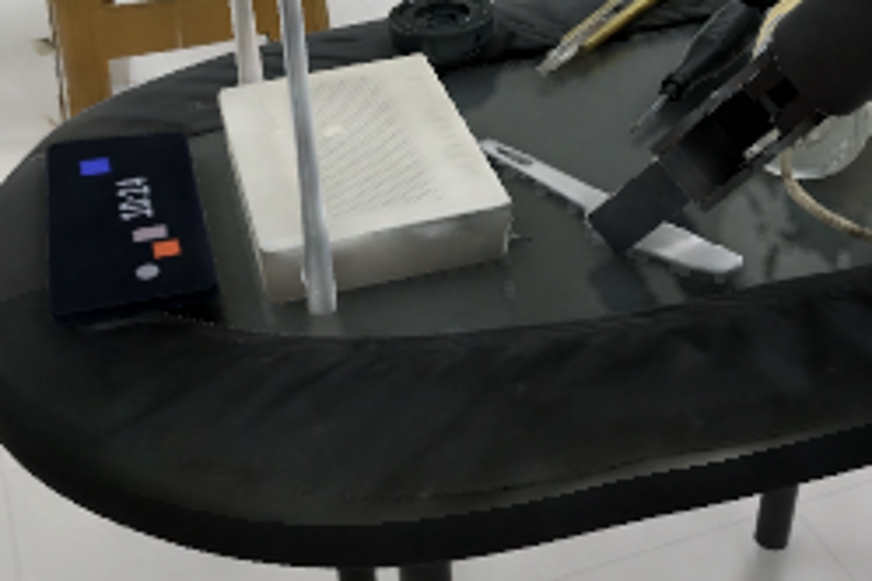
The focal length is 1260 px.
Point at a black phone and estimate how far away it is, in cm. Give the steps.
Location: (131, 236)
Edge pixels: (49, 237), (202, 210)
Span in the image = sqrt((202 - 49)^2 + (237 - 210)^2) = 155 px
Physical span ≈ 6.7 cm
Depth = focal length * physical span / span in the image = 1260 * 6.7 / 155 = 54.5 cm
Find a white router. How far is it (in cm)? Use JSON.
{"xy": [379, 127], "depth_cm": 56.6}
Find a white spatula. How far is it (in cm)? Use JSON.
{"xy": [695, 253], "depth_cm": 52.2}
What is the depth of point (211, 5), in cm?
147.9
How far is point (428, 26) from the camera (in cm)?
66.8
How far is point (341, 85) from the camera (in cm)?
60.2
